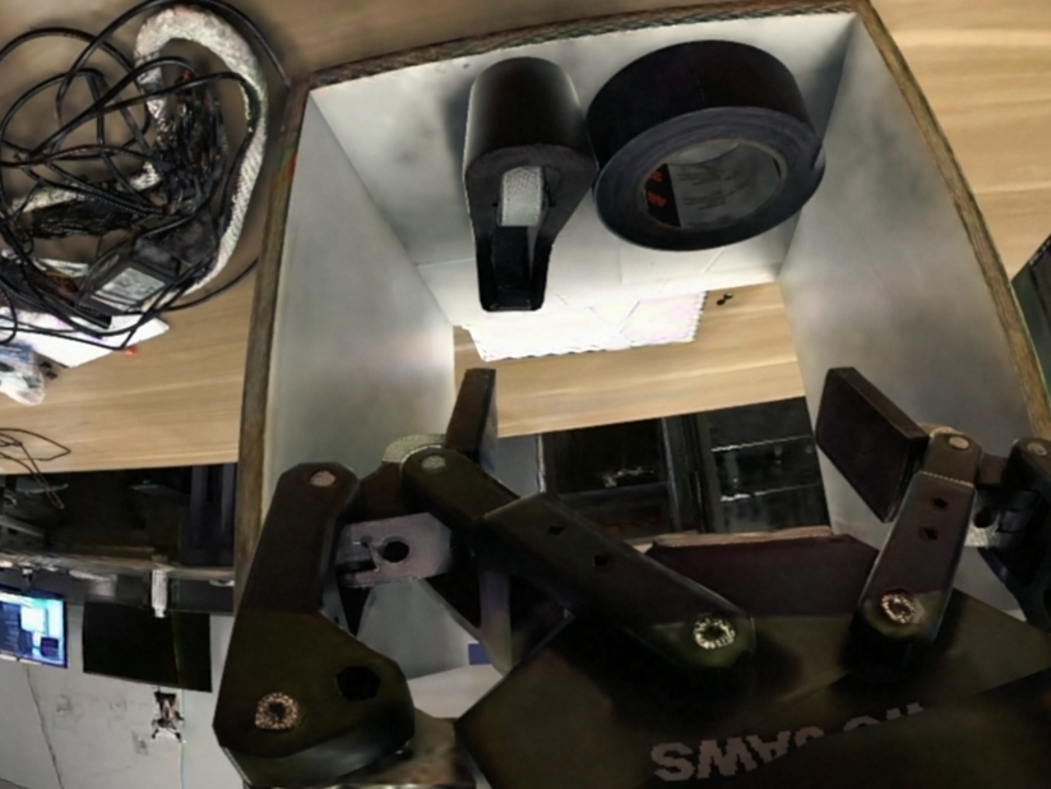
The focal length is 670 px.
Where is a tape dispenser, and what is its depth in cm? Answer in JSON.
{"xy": [512, 227], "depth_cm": 36.7}
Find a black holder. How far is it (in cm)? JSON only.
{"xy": [504, 109], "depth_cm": 29.1}
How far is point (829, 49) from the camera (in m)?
0.317
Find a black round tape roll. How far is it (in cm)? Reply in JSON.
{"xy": [677, 106], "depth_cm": 29.6}
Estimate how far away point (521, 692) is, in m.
0.072
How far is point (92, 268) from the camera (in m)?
0.439
